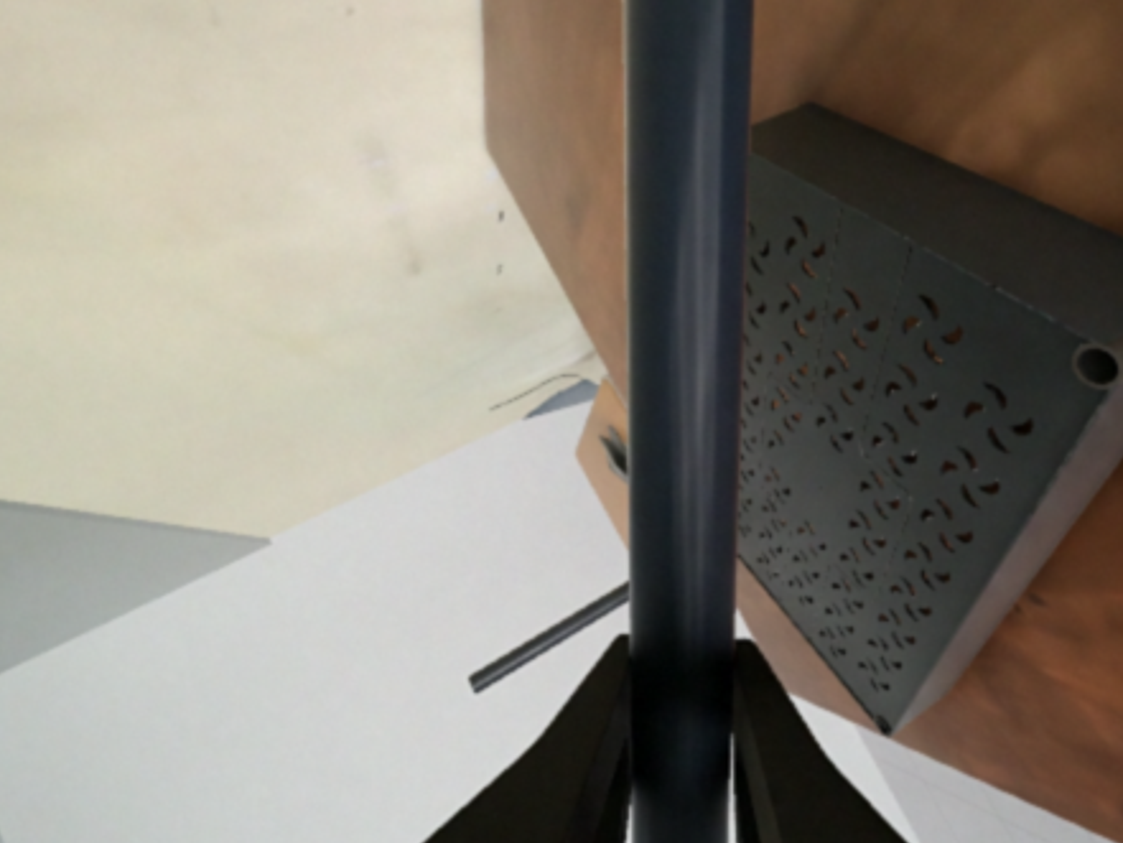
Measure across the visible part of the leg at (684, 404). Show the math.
True size ≈ 1.5 cm
Edges: (627, 404), (740, 404)
Apparent size = 740 − 627 = 113 px
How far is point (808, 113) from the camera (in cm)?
33.5
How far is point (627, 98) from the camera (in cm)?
7.7
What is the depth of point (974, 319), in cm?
24.5
